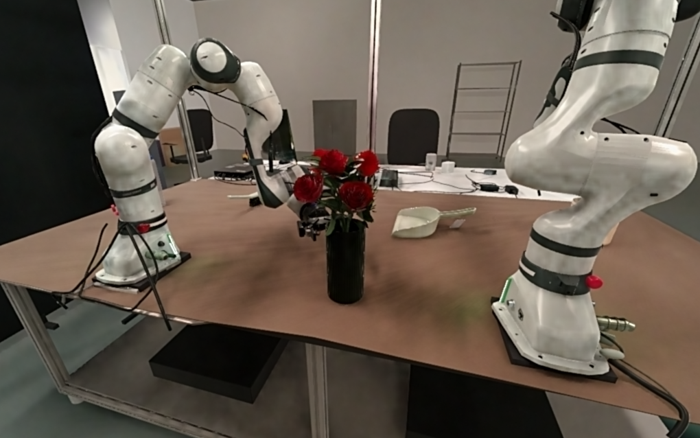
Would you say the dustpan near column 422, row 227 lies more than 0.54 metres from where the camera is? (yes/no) yes
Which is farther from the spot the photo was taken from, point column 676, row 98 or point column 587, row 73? point column 676, row 98
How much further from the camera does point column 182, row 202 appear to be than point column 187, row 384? 0.299 metres
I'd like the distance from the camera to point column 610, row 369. 0.554 metres
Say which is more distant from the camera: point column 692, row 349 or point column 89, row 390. point column 89, row 390
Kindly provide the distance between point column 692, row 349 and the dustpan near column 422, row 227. 0.661 metres
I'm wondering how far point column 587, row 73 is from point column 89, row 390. 1.852 metres
